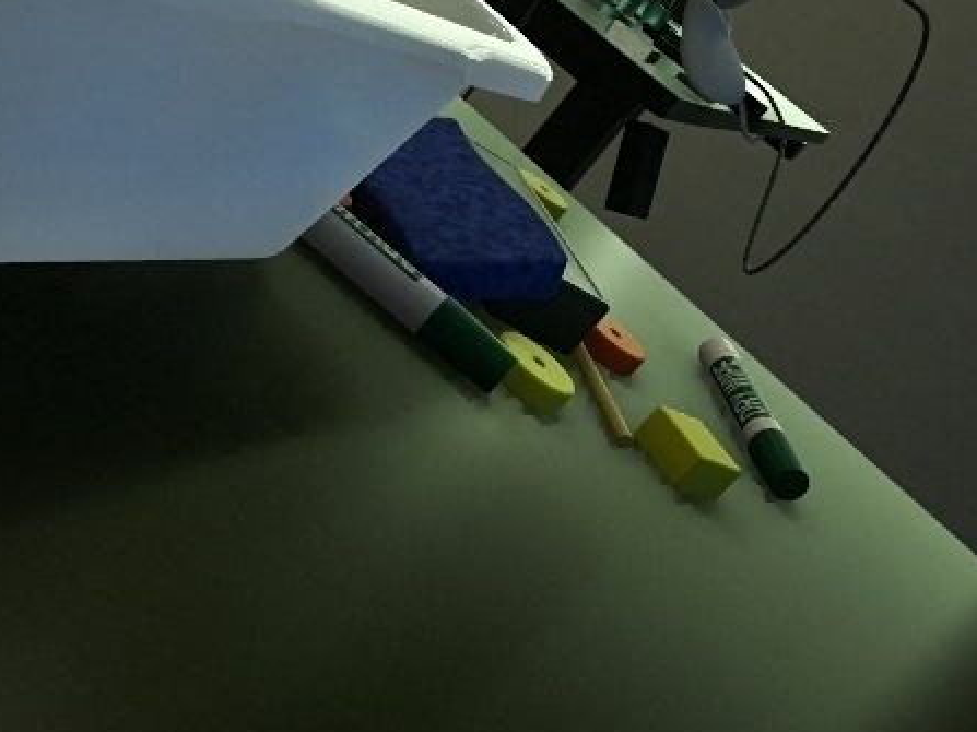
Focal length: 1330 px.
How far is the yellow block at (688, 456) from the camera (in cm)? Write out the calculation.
Physical size ≈ 4.0 cm
Opposite edges: (652, 413), (720, 495)
Size in pixels = √((720 - 652)² + (495 - 413)²) = 107 px
Depth = focal length · physical size / size in pixels = 1330 · 4.0 / 107 = 49.7 cm
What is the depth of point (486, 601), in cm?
33.9
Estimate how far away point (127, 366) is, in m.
0.324
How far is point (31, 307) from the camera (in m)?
0.318
